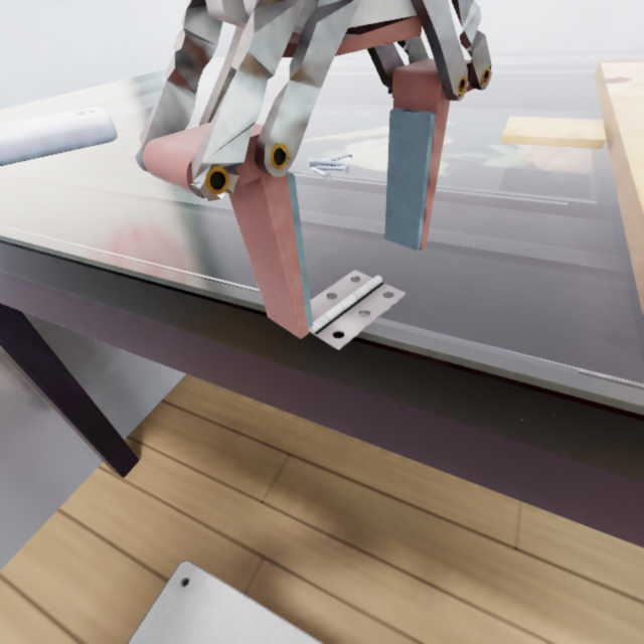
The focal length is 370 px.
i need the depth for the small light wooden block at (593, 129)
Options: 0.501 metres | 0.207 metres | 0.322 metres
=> 0.322 metres
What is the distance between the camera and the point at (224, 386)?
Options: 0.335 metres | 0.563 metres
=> 0.335 metres
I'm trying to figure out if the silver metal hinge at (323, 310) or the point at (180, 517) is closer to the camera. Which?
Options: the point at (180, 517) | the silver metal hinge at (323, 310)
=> the silver metal hinge at (323, 310)
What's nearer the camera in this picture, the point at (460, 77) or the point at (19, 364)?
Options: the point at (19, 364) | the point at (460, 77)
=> the point at (460, 77)
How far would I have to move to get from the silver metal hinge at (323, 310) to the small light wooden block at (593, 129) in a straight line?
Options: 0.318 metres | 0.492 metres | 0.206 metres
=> 0.318 metres
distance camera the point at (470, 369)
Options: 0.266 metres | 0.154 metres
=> 0.154 metres
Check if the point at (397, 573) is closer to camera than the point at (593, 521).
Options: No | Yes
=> No
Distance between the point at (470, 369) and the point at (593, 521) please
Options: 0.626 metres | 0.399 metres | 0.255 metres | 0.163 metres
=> 0.163 metres
